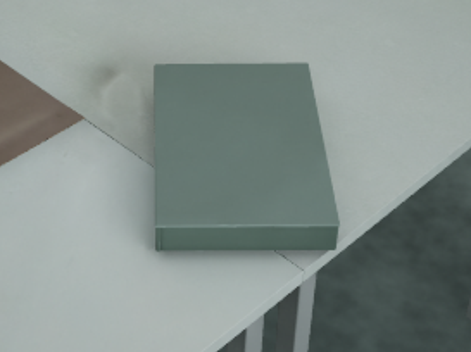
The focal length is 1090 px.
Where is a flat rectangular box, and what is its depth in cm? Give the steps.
Pixel: (264, 192)
Edges: (155, 157), (325, 155)
Span in the image = sqrt((325 - 155)^2 + (157 - 155)^2) = 170 px
True span ≈ 25.9 cm
Distance = focal length * true span / span in the image = 1090 * 25.9 / 170 = 166.1 cm
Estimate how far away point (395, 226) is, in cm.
266.3
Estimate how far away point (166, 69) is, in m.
1.842
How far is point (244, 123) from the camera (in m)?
1.723
